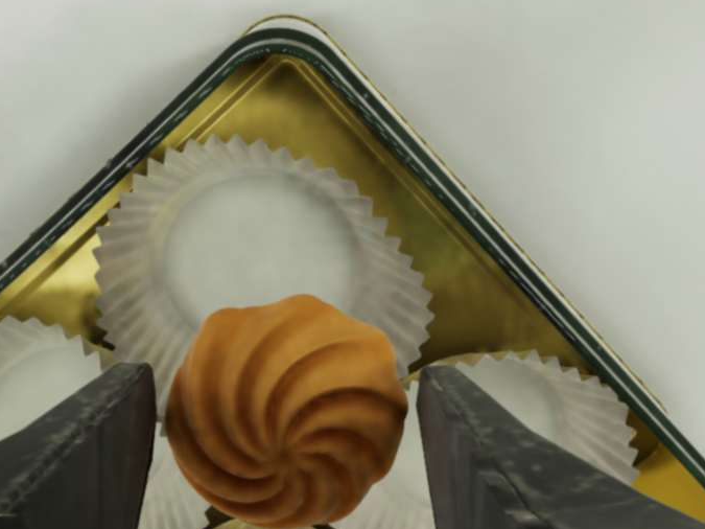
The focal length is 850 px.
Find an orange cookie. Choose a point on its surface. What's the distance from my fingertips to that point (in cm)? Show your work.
Where the fingertips would meet: pixel (284, 362), depth ≈ 14.5 cm
Orange cookie: pixel (277, 383), depth ≈ 13.8 cm
Forward = object depth - fingertip depth = 13.8 - 14.5 = -0.7 cm
Right of the fingertips ≈ -0.1 cm
Down from the fingertips ≈ 0.2 cm
Straight-line distance = √(forward² + right² + down²) = √((-0.7)² + (-0.1)² + 0.2²) = 0.7 cm
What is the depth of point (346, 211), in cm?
22.3
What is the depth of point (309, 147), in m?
0.224
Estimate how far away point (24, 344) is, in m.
0.229
